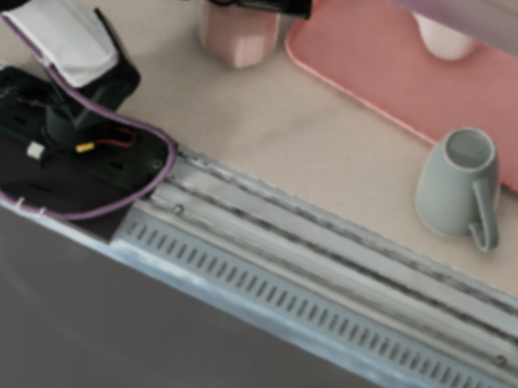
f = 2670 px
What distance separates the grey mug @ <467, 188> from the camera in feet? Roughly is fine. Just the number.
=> 8
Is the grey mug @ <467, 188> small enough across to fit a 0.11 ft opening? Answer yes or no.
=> no
